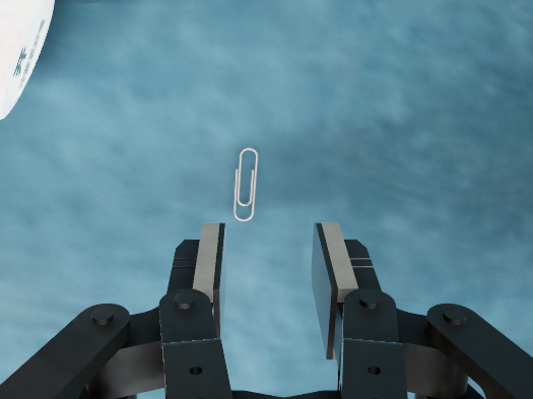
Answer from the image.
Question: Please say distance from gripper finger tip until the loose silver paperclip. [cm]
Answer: I estimate 5.2 cm.

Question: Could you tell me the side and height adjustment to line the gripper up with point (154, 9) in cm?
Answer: 3.6 cm to the left and 6.0 cm up in the gripper frame.

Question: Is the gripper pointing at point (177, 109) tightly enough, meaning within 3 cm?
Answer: Nope.

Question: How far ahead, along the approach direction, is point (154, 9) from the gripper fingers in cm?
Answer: About 5.4 cm along the axis.

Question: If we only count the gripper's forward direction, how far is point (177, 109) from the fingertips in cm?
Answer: Roughly 5.3 cm.

